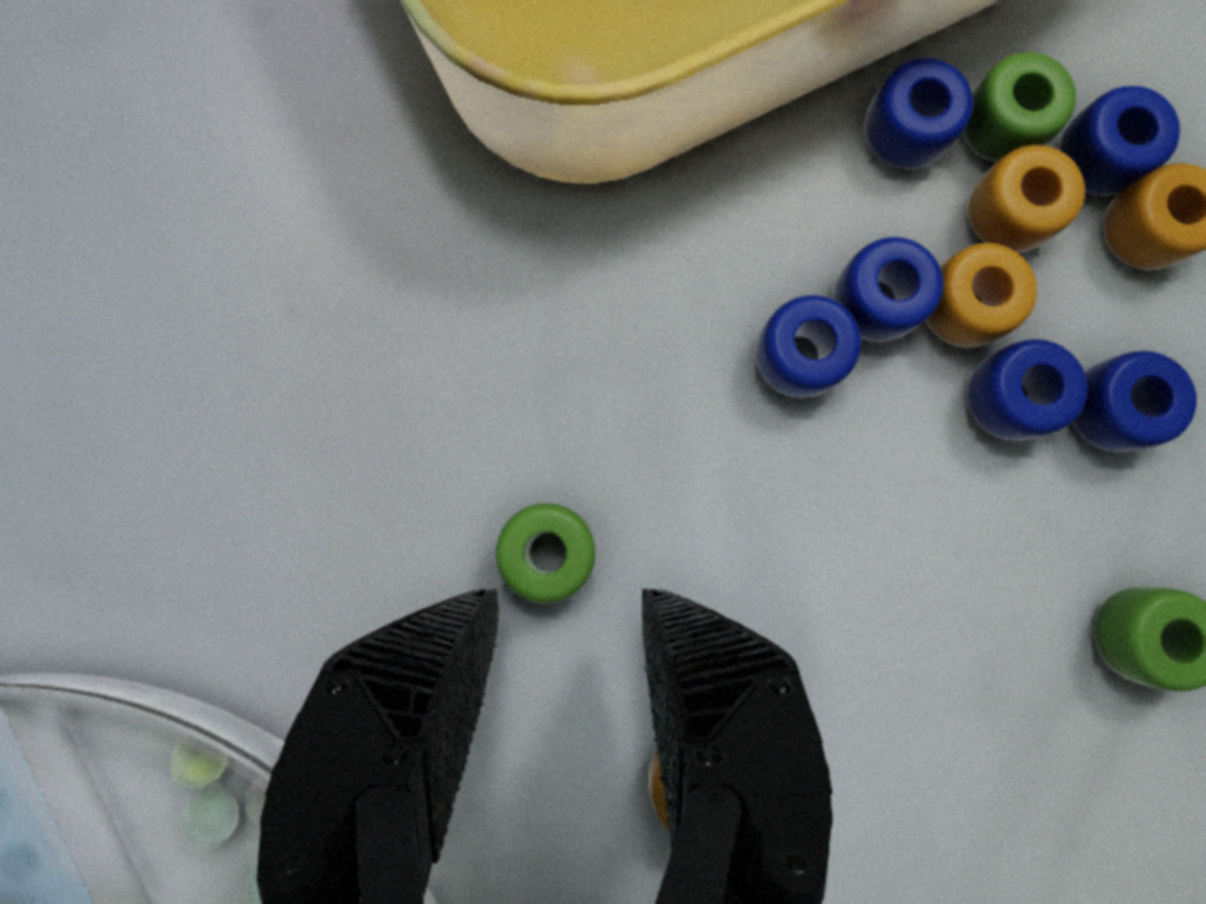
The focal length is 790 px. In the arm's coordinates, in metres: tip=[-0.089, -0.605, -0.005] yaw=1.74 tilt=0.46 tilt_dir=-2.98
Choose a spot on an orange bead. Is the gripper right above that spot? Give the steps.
Orange bead: at (1041, 187)
Where the gripper would land: (573, 594)
Gap right in the picture ≈ 0.140 m
Gap up in the picture ≈ 0.121 m
Picture right, in the arm's axes = (cos(yaw), sin(yaw)) = (cos(1.74), sin(1.74)) = (-0.168, 0.986)
Picture up, in the arm's axes = (-sin(yaw), cos(yaw)) = (-0.986, -0.168)
Move = gap right · picture right + gap up · picture up = 0.140 · (-0.168, 0.986) + 0.121 · (-0.986, -0.168) = (-0.143, 0.118) m
New position = tip + move = (-0.089, -0.605) + (-0.143, 0.118) = (-0.232, -0.487) m
Length of the move = √((-0.143)² + 0.118²) = 0.185 m
Lined up (within 0.02 m)? 0.185 ≥ 0.02, so no
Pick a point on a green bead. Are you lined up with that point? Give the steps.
Green bead: at (1173, 628)
Where the gripper would land: (573, 594)
Gap right in the picture ≈ 0.171 m
Gap up in the picture ≈ -0.009 m
Picture right, in the arm's axes = (cos(yaw), sin(yaw)) = (cos(1.74), sin(1.74)) = (-0.168, 0.986)
Picture up, in the arm's axes = (-sin(yaw), cos(yaw)) = (-0.986, -0.168)
Move = gap right · picture right + gap up · picture up = 0.171 · (-0.168, 0.986) + (-0.009) · (-0.986, -0.168) = (-0.020, 0.170) m
New position = tip + move = (-0.089, -0.605) + (-0.020, 0.170) = (-0.109, -0.435) m
Length of the move = √((-0.020)² + 0.170²) = 0.171 m
Lined up (within 0.02 m)? 0.171 ≥ 0.02, so no
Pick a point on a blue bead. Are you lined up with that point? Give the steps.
Blue bead: at (776, 366)
Where the gripper would land: (573, 594)
Gap right in the picture ≈ 0.058 m
Gap up in the picture ≈ 0.065 m
Picture right, in the arm's axes = (cos(yaw), sin(yaw)) = (cos(1.74), sin(1.74)) = (-0.168, 0.986)
Picture up, in the arm's axes = (-sin(yaw), cos(yaw)) = (-0.986, -0.168)
Move = gap right · picture right + gap up · picture up = 0.058 · (-0.168, 0.986) + 0.065 · (-0.986, -0.168) = (-0.074, 0.046) m
New position = tip + move = (-0.089, -0.605) + (-0.074, 0.046) = (-0.163, -0.559) m
Length of the move = √((-0.074)² + 0.046²) = 0.087 m
Lined up (within 0.02 m)? 0.087 ≥ 0.02, so no
